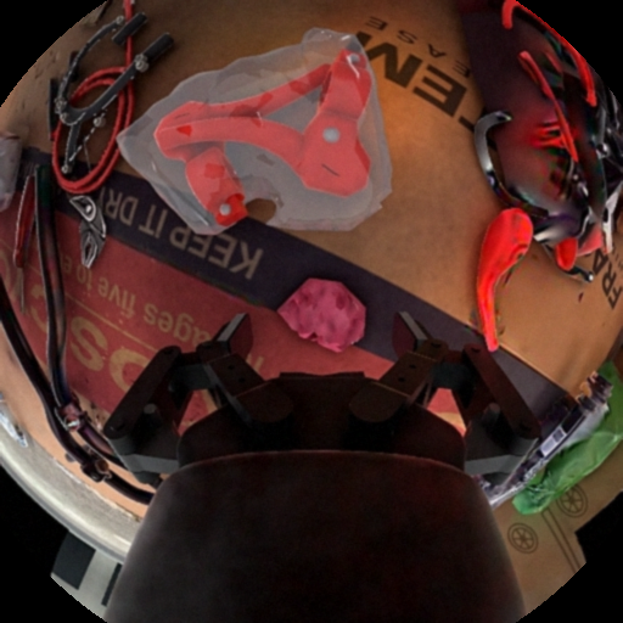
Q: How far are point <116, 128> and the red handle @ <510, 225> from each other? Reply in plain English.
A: About 29.2 centimeters, straight-line.
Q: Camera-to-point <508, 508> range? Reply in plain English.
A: 25.9 centimeters or so.
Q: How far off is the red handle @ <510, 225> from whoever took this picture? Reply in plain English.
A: Somewhere near 12.8 centimeters.
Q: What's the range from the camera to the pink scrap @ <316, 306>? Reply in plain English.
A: The pink scrap @ <316, 306> sits about 16.8 centimeters away.
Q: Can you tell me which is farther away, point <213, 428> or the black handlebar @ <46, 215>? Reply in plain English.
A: The black handlebar @ <46, 215>.
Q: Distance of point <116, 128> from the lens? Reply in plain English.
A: I'd estimate 11.8 centimeters.
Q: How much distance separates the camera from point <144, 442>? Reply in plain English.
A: Somewhere near 6.2 centimeters.
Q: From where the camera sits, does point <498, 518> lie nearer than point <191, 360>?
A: no
